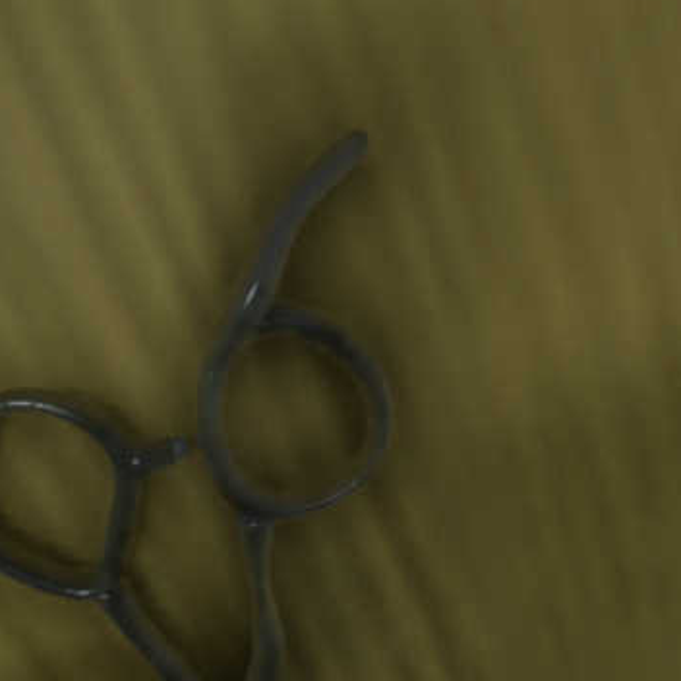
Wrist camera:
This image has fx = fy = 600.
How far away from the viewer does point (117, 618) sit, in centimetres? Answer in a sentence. Along the camera's viewing axis, point (117, 618) is 7.0 cm out.
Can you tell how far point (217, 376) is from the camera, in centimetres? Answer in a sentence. The camera sees point (217, 376) at a depth of 7.0 cm.
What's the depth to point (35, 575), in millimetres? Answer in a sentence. The distance between the lens and point (35, 575) is 68 mm.
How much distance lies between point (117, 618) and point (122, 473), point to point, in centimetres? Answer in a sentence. As the crow flies, point (117, 618) to point (122, 473) is 2.1 cm.
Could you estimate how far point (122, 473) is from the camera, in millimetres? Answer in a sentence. The camera is separated from point (122, 473) by 68 mm.
